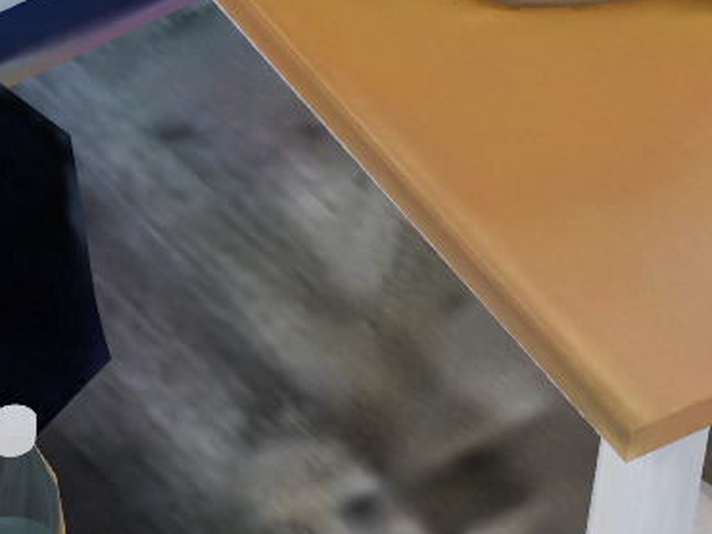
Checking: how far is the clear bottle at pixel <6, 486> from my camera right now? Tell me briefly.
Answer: 4.35 meters, roughly.
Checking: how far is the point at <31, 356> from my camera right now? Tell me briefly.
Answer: 4.40 meters, roughly.
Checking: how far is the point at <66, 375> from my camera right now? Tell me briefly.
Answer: 4.41 meters, roughly.
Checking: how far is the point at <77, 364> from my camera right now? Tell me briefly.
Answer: 4.42 meters, roughly.
